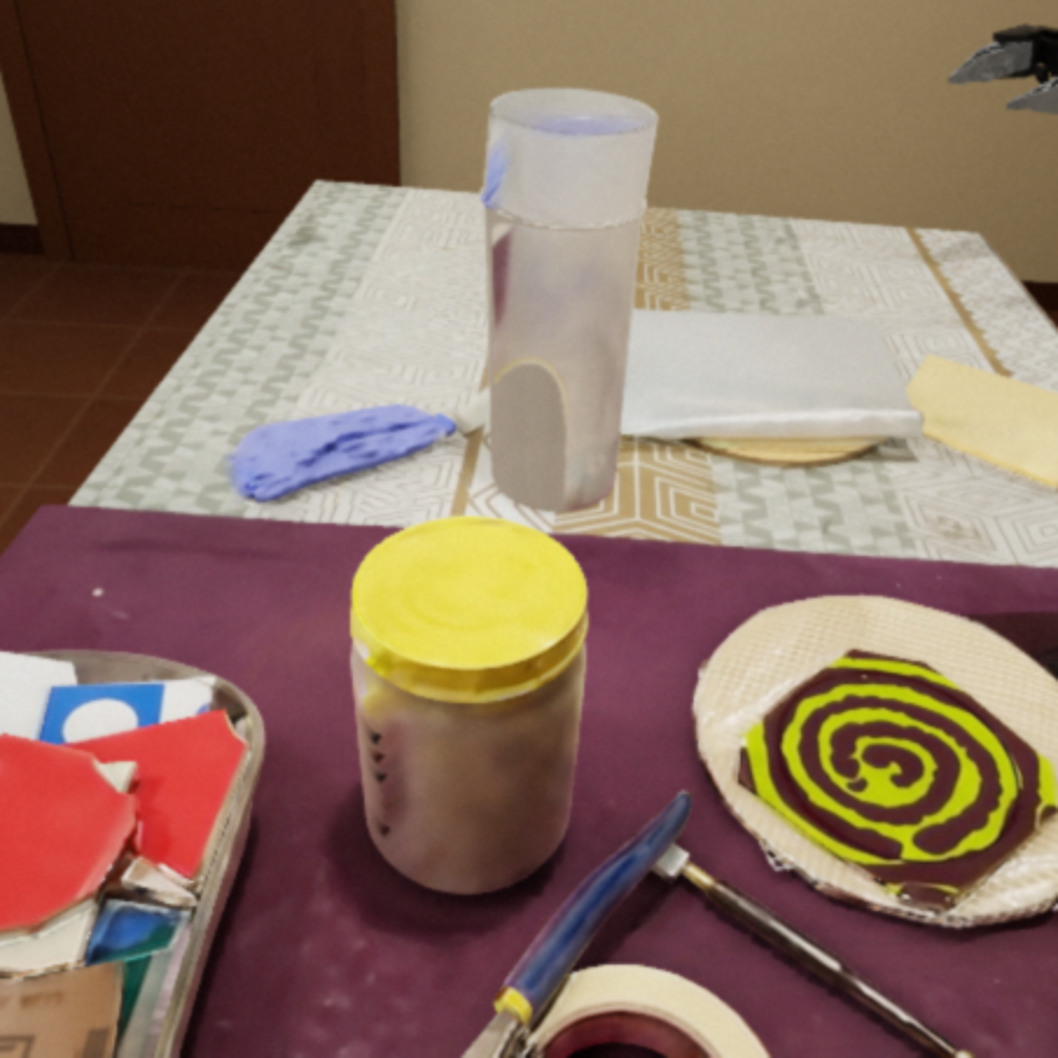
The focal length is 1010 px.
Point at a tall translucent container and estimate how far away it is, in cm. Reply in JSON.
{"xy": [538, 325], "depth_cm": 57.6}
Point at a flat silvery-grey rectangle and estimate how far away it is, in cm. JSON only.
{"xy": [715, 398], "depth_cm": 74.6}
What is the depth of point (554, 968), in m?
0.363
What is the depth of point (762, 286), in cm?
97.3
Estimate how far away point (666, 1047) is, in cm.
37.2
